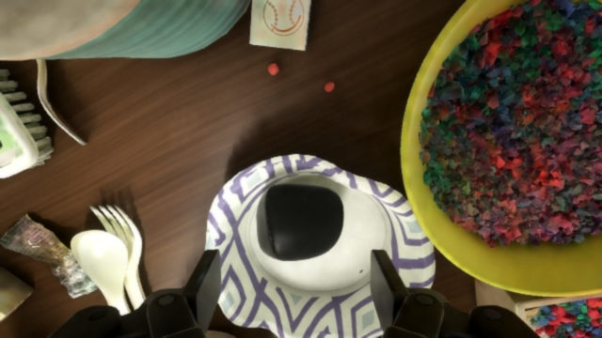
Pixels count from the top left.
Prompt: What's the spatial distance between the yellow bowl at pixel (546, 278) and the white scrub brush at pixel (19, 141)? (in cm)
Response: About 31.5 centimeters

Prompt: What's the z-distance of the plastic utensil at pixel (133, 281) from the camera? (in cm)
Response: About 26.7 centimeters

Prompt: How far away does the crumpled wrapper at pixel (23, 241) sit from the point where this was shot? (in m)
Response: About 0.262 meters

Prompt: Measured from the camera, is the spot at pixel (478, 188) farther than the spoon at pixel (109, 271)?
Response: No

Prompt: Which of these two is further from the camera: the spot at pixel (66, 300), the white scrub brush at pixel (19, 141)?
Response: The spot at pixel (66, 300)

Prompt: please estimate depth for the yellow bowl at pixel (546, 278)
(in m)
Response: About 0.199 meters

